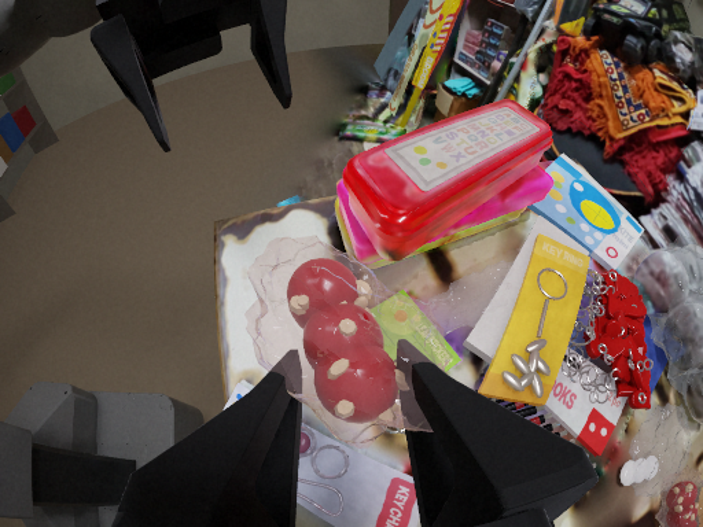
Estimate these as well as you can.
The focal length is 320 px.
1. Who is nearer to the camera, the yellow keychain card seen at (x=558, y=284) or the red pencil box seen at (x=396, y=180)?
red pencil box
2. Say the depth of the point at (x=411, y=450). I need it in centimetres.
8.8
3. How much is the distance from the yellow keychain card seen at (x=558, y=284) to the red pencil box seen at (x=396, y=180)? I need it in centimetres.
17.2
4. How far into the scene is the clear plastic bag seen at (x=324, y=365), counting from the camera? I need it in centimetres.
9.1
